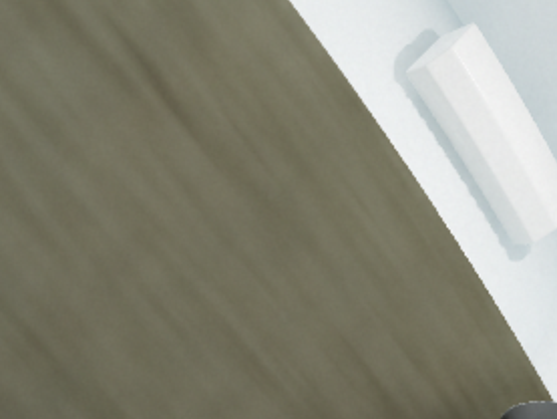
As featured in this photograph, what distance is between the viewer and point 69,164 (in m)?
0.071

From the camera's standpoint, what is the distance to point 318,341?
0.282ft

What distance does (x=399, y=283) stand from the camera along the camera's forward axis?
0.307 ft

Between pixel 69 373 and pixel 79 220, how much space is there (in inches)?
0.74

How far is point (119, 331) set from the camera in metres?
0.073

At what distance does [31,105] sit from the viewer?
0.069 m

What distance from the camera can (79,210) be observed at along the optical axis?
71 millimetres

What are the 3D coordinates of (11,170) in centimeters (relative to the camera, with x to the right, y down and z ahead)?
(-3.2, -0.5, 6.7)

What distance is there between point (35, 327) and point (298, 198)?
0.040m

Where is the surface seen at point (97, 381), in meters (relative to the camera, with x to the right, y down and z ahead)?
(-0.022, 0.021, 0.071)

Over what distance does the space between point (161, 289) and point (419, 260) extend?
4.3cm

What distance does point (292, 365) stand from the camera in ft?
0.275

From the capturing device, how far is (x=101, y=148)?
2.88 inches

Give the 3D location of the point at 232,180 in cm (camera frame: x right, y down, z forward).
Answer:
(-0.6, -0.4, 8.1)

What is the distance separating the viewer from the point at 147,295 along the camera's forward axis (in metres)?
0.075
